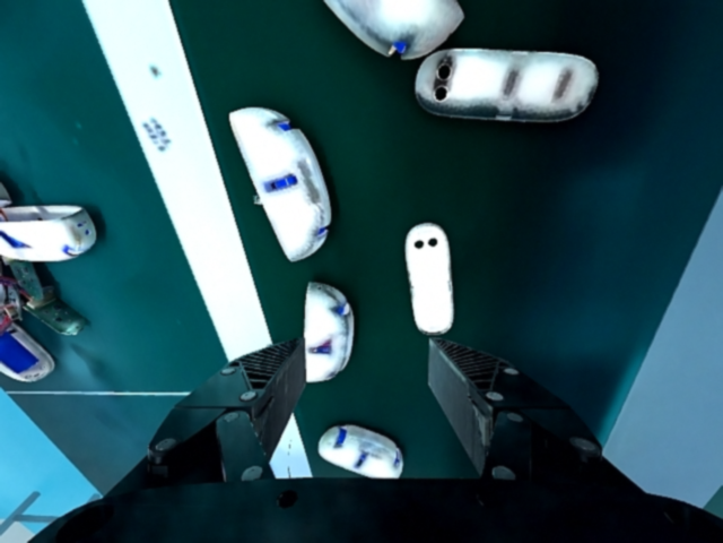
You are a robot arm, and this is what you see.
In three-dimensional space, how far apart are the white strip at pixel <190, 184> and the white shell at pixel <333, 312> in mm? Leave out the unit.
142

Compute the real length of the white cover at pixel <521, 71>. I need it in mm. Leave out the unit.
99

What's the distance to the white strip at pixel <190, 184> from the camera position in mm? Leave out the unit.
199

